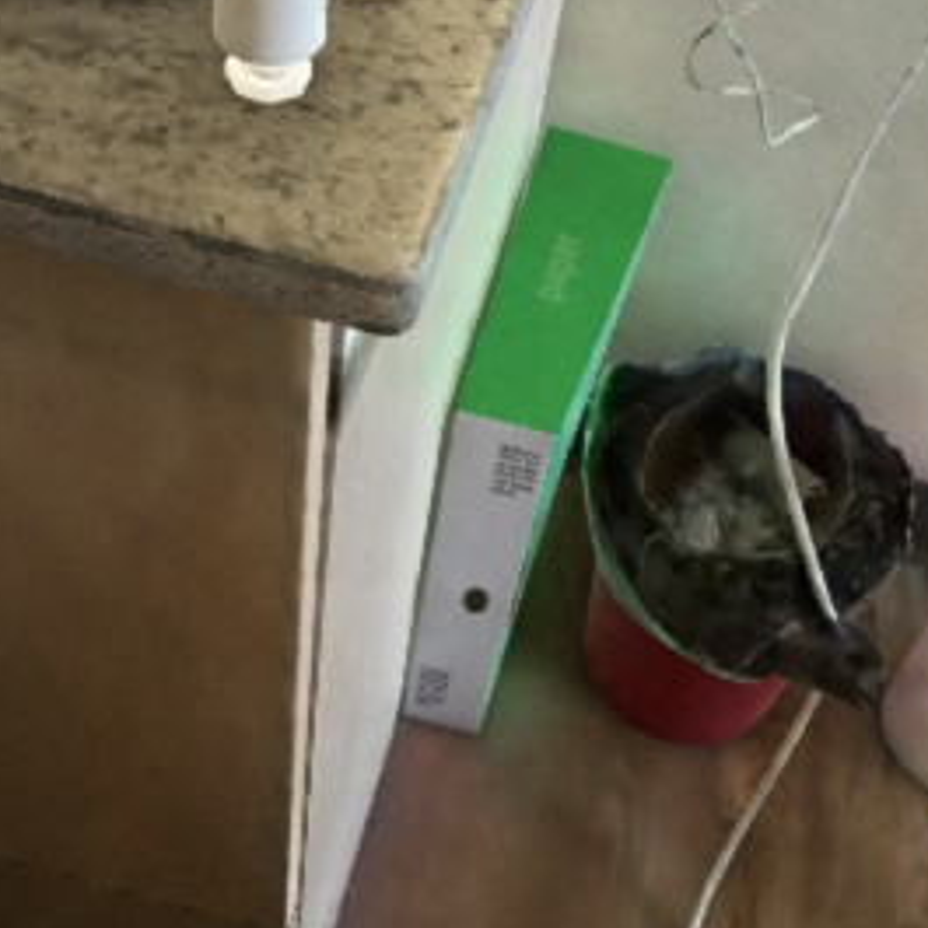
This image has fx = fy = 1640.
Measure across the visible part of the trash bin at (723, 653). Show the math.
Physical span ≈ 29.6 cm
Opposite edges: (745, 347), (752, 727)
Span in the image = √((752 − 745)² + (727 − 347)²) = 380 px
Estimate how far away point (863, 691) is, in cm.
102.4
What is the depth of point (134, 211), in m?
0.407
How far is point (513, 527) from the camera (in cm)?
100.5
